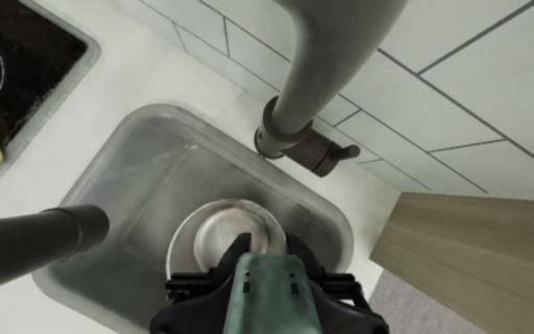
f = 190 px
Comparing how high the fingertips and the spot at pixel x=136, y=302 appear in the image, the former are higher.
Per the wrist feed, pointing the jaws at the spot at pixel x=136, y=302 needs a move down.
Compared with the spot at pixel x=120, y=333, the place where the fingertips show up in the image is higher.
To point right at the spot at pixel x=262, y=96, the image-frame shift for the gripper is up.
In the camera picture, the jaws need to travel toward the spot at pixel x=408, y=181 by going up.
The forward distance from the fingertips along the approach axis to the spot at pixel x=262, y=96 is 0.047 m.
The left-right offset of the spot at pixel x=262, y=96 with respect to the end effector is 0.005 m left.
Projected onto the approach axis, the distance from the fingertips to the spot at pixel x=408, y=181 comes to 0.026 m.
